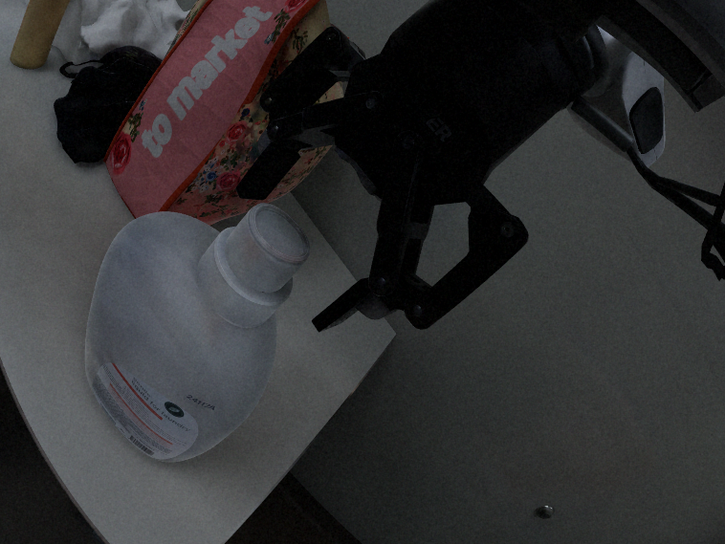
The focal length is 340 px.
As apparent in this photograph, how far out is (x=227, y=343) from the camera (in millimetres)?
185

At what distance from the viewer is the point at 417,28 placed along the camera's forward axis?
0.10 metres

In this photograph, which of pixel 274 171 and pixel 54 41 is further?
pixel 54 41

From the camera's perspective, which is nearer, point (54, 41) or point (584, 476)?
point (54, 41)

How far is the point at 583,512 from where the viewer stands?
0.75m

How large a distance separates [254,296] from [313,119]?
9.6 cm

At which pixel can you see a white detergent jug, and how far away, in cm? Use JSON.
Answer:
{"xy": [192, 348], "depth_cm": 18.0}

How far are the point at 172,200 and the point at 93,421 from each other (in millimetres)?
325

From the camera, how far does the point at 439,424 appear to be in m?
0.88

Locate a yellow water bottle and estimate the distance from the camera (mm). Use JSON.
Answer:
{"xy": [42, 61], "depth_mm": 375}

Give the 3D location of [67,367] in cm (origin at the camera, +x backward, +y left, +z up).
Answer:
(-26.2, 32.3, -10.5)

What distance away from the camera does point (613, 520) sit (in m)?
0.71

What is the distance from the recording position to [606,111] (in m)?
0.12

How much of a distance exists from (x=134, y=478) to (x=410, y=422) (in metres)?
0.79

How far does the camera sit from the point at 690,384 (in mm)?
564

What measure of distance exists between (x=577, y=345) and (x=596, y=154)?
0.44 m

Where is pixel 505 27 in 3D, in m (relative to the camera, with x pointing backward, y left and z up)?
(-0.086, -0.048, 0.082)

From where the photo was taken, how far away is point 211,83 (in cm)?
40.7

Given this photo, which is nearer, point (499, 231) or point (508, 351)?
point (499, 231)
